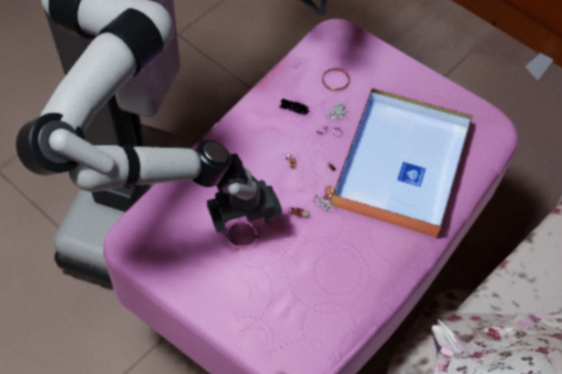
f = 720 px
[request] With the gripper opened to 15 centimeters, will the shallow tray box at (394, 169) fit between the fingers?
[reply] No
